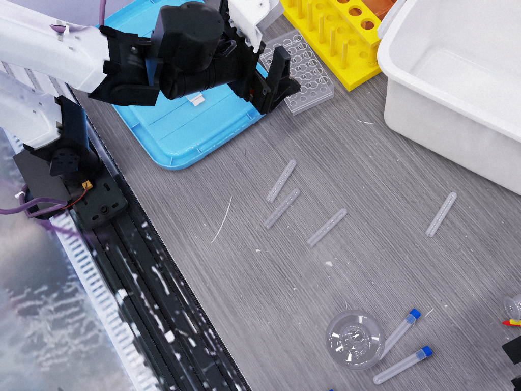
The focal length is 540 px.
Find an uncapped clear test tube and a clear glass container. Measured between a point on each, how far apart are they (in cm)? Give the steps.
Uncapped clear test tube: at (448, 205), depth ≈ 79.3 cm
Clear glass container: at (351, 331), depth ≈ 66.4 cm
Offset across the image ≈ 22.4 cm
Depth offset = 79.3 - 66.4 = 12.9 cm
Total distance = √(offset across the image² + depth offset²) = √(22.4² + 12.9²) = 25.8 cm
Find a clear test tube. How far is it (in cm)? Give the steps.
Pixel: (380, 378)
Opposite edges: (373, 382), (424, 352)
Size in pixels = √((424 - 373)² + (382 - 352)²) = 59 px
Physical size ≈ 7.9 cm
Distance from the camera = focal length · physical size / size in pixels = 540 · 7.9 / 59 = 72.3 cm
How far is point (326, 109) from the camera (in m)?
0.887
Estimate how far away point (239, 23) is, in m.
0.685
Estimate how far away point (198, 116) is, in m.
0.894
